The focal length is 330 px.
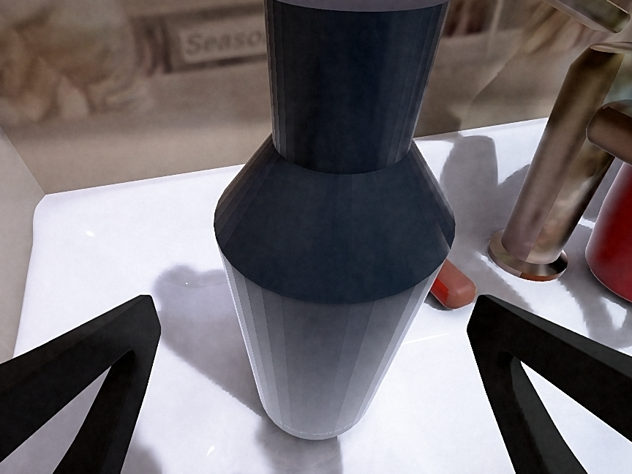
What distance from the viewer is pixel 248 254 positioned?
0.07m

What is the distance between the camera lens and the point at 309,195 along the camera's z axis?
0.205ft

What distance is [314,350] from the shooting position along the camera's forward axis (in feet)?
0.26

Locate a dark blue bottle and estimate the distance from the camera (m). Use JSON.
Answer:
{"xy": [377, 249], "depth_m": 0.065}

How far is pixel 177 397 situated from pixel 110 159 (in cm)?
14.9

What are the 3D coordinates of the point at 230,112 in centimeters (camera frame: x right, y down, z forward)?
(-5.2, -7.6, 20.3)

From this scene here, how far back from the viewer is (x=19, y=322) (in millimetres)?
167

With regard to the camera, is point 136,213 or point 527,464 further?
point 136,213

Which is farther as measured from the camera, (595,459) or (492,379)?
(595,459)

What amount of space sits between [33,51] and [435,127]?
23.9 centimetres

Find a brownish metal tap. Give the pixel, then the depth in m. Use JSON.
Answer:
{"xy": [592, 137], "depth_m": 0.163}

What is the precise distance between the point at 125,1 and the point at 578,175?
0.24 metres

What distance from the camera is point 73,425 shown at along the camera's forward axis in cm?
14.3

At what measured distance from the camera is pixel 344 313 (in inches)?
2.65

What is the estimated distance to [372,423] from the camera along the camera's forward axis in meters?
0.17

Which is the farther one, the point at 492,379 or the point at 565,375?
the point at 492,379

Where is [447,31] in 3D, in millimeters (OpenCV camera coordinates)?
(77, -120, 203)

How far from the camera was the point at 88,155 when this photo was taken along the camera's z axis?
0.655 ft

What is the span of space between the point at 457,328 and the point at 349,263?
0.527 ft
